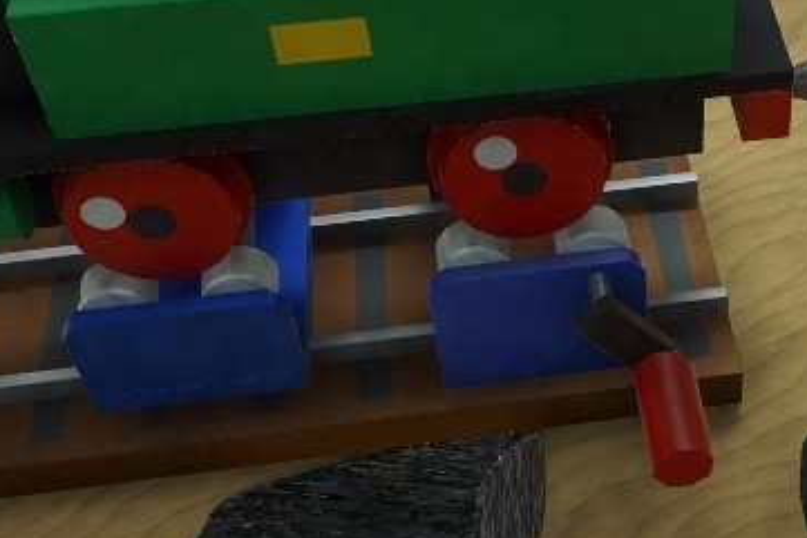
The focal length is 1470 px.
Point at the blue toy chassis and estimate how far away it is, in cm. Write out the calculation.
Location: (179, 338)
Edges: (67, 321), (312, 291)
Apparent span = sqrt((312 - 67)^2 + (321 - 291)^2) = 247 px
Actual span ≈ 4.6 cm
Depth = focal length * actual span / apparent span = 1470 * 4.6 / 247 = 27.4 cm
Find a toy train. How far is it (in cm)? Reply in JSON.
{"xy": [486, 170], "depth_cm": 24.5}
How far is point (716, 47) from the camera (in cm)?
22.8
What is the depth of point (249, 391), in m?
0.266
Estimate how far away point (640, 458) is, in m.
0.273
